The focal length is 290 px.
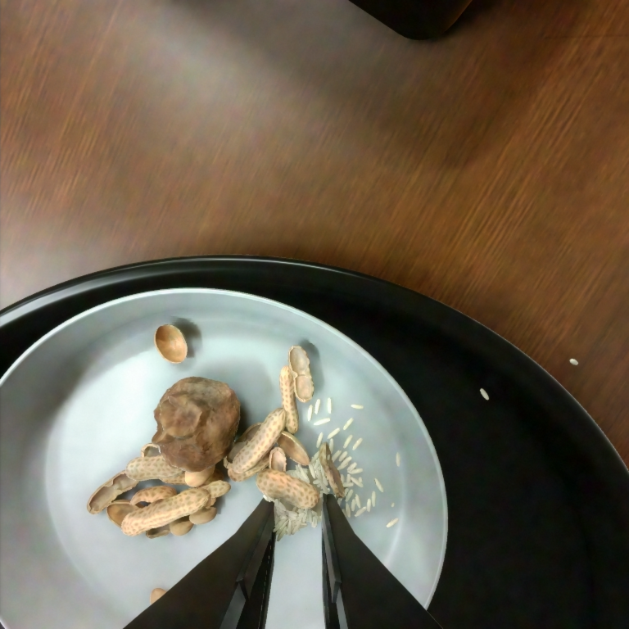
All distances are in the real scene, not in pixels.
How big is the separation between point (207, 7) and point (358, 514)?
219 millimetres

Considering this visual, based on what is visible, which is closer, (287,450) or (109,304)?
(109,304)

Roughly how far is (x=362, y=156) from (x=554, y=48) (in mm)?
85

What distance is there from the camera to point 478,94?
116mm

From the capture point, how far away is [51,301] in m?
0.102

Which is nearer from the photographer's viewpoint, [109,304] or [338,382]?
[109,304]

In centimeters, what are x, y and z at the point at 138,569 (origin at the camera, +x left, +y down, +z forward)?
(8.2, 11.9, 13.4)

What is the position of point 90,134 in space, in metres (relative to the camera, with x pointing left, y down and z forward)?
(0.092, -0.074, 0.118)

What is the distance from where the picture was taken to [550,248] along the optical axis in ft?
0.403

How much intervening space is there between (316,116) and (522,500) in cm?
19.2

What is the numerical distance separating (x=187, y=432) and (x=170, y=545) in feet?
0.240

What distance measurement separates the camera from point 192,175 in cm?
12.0

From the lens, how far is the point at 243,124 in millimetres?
118

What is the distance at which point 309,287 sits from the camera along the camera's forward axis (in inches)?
4.10

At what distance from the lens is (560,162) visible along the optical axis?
0.389 ft

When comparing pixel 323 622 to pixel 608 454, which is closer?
pixel 608 454

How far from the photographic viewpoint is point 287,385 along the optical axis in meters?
0.119
